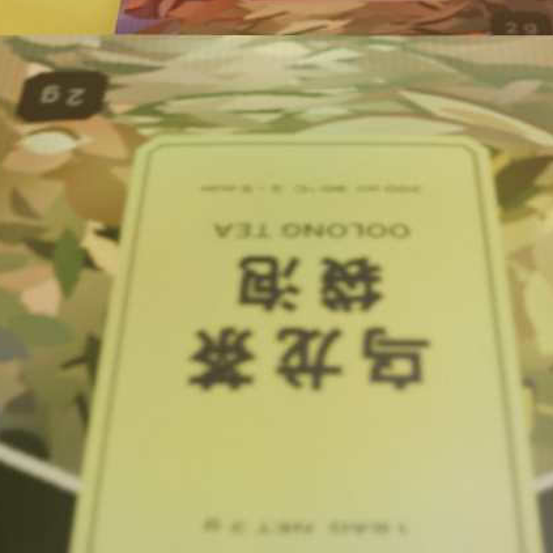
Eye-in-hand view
From the lens, pixel (x=191, y=300) is about 3.1 in away.
Pixel (x=441, y=229) appears at a camera distance of 3.2 in.
Pixel (x=493, y=345) appears at a camera distance of 2.9 in.
Pixel (x=224, y=420) sits 2.8 in from the camera.
From where the picture was taken, pixel (x=260, y=216) is about 3.3 in away.
The estimated depth of pixel (x=354, y=20) from the camera is 5.6 in.
The distance between the lens and pixel (x=241, y=136) is 3.6 in.
The segment joining pixel (x=441, y=229) and pixel (x=493, y=345) has a length of 0.5 in.
